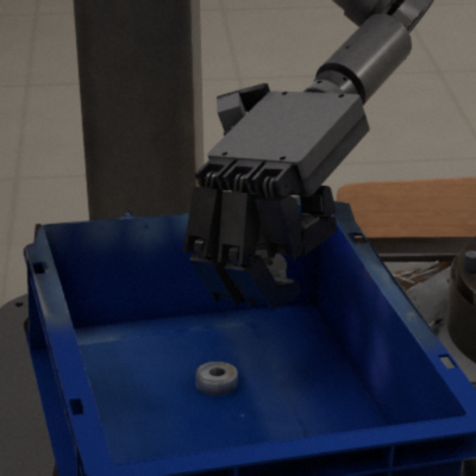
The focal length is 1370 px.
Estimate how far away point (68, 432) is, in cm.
114.0
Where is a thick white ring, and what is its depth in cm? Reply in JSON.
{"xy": [215, 380], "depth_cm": 121.3}
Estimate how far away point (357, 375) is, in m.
1.264
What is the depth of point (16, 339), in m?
2.009
